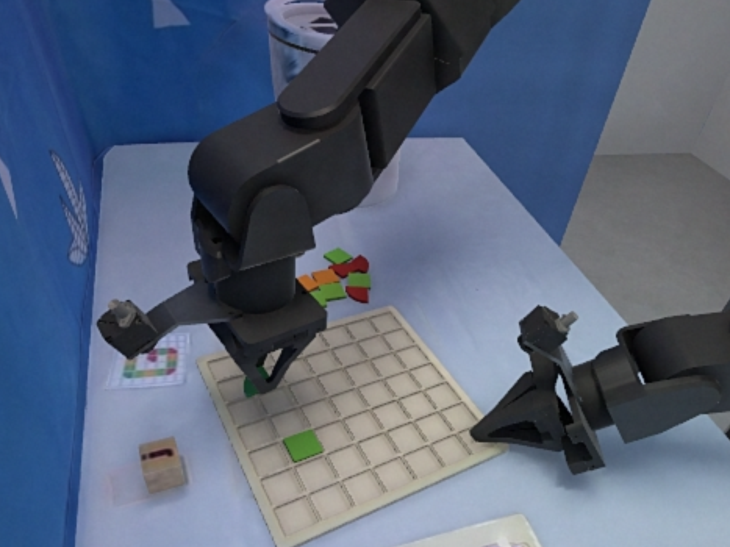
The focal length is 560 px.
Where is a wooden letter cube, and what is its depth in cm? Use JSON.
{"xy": [160, 464], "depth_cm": 42.1}
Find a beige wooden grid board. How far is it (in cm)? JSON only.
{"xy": [386, 447], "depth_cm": 49.1}
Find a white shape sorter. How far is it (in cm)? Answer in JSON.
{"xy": [279, 25], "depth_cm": 65.1}
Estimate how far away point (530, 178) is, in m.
1.153
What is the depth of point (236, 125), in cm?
34.8
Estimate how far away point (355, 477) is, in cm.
46.5
